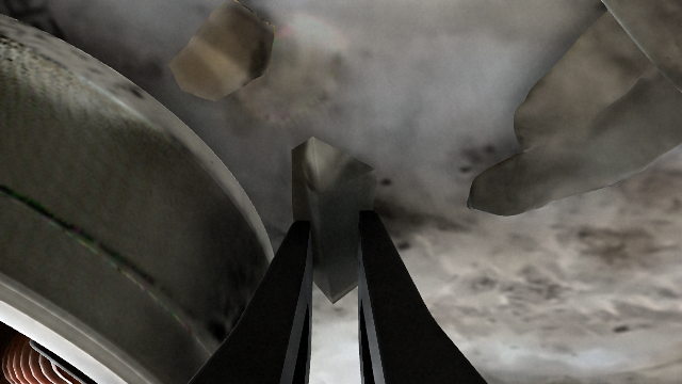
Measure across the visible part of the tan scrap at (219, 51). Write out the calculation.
True size ≈ 1.1 cm
Opposite edges: (196, 32), (253, 79)
Size in pixels = √((253 − 196)² + (79 − 32)²) = 74 px
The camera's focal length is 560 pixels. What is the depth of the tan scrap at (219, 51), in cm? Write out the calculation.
Depth = focal length × true size ÷ size in pixels = 560 × 1.1 ÷ 74 = 8.3 cm
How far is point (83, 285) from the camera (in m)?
0.067
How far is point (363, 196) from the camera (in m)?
0.100
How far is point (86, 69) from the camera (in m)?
0.084
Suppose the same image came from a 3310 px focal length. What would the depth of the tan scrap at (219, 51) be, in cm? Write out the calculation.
Depth = focal length × true size ÷ size in pixels = 3310 × 1.1 ÷ 74 = 49.2 cm
